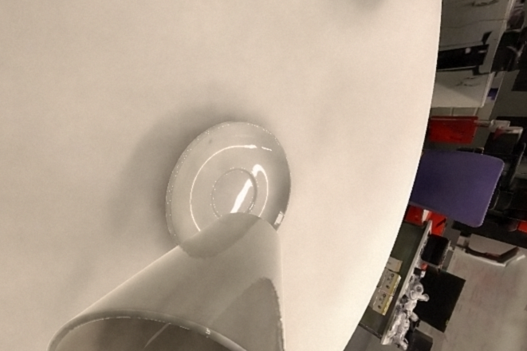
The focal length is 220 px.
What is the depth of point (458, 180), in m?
1.445
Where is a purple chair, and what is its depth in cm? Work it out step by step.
Location: (461, 183)
Edges: (443, 216), (465, 151)
Size in pixels = sqrt((465 - 443)**2 + (216 - 151)**2) = 69 px
Real size ~ 45.4 cm
Distance from the camera = focal length * real size / size in pixels = 220 * 45.4 / 69 = 144.8 cm
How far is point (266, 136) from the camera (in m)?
0.218
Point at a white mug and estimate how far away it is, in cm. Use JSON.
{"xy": [186, 309], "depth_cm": 6.6}
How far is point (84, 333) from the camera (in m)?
0.084
